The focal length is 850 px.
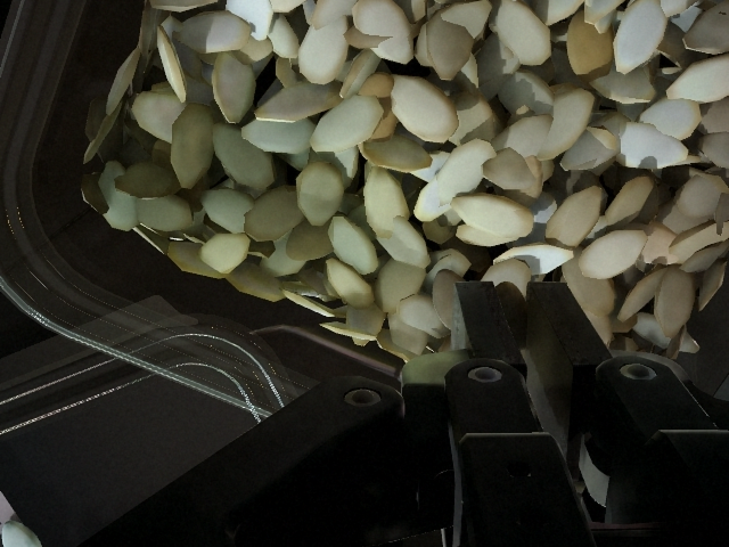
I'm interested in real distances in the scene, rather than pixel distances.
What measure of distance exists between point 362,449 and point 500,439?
0.021 meters

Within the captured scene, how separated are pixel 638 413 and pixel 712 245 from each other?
111 millimetres

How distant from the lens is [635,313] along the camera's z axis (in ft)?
0.718

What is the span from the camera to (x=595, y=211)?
198mm

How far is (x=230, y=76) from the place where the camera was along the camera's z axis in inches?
7.61

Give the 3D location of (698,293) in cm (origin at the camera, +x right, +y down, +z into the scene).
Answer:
(8.5, 0.5, 21.6)

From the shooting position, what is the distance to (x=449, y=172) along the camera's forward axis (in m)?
0.195

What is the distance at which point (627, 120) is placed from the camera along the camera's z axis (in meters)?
0.199

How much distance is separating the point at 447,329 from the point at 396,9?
0.273 ft

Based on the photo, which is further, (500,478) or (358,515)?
(358,515)

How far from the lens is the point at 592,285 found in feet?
0.682

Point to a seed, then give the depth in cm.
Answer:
(386, 131), 19.5 cm

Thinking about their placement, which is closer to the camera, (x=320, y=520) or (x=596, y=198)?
(x=320, y=520)

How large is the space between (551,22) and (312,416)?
11.5cm

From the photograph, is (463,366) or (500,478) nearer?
(500,478)

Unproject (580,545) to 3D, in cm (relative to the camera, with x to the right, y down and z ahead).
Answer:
(2.1, 2.6, 8.3)

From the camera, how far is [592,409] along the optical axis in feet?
0.422

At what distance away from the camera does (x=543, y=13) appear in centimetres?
18.7
